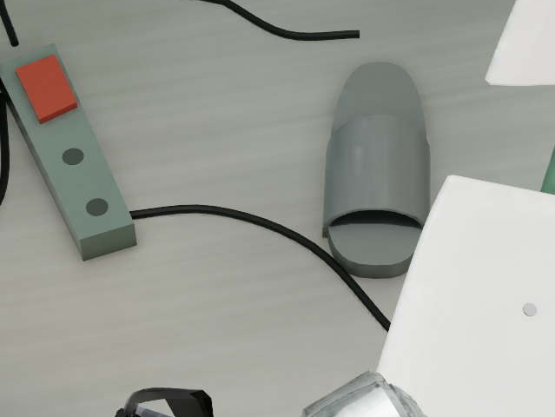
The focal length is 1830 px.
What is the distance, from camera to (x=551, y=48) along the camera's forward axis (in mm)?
1200

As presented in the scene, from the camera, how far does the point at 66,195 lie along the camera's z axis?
1807 mm

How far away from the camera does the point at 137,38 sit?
6.530 ft

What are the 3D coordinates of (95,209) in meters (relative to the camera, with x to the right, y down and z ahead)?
(-0.178, 0.001, 1.794)

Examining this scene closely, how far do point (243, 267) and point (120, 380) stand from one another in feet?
0.57

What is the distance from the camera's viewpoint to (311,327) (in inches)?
68.61

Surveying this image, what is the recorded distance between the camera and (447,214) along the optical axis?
48.58 inches

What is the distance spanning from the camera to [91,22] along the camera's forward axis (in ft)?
6.59

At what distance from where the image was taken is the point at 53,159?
183.7 centimetres

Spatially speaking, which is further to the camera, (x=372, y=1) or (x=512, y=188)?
(x=372, y=1)

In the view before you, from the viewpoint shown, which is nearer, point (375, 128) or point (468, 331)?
point (468, 331)

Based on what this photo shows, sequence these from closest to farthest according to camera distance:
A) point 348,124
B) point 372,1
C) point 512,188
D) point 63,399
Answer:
point 512,188 < point 63,399 < point 348,124 < point 372,1

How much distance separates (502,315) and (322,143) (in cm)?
68.8

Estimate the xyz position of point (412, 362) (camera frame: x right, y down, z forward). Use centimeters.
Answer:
(8.7, 10.0, 118.5)

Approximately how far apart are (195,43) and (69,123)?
0.19 metres

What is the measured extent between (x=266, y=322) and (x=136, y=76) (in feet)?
1.16

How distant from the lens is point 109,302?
1.77m

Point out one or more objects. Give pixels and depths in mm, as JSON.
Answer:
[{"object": "power strip", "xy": [81, 191], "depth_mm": 1810}, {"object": "grey slipper", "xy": [367, 241], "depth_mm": 1778}]
